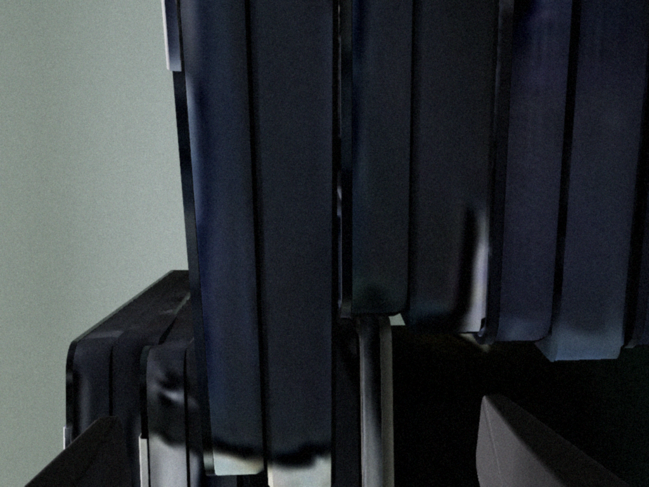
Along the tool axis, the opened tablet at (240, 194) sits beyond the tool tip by 3.4 centimeters.
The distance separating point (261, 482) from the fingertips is 11.1 centimeters.
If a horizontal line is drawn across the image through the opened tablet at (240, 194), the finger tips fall below it.
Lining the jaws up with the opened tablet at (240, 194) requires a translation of 0.9 centimeters left and 2.4 centimeters up.
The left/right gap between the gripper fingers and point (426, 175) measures 2.3 centimeters right.
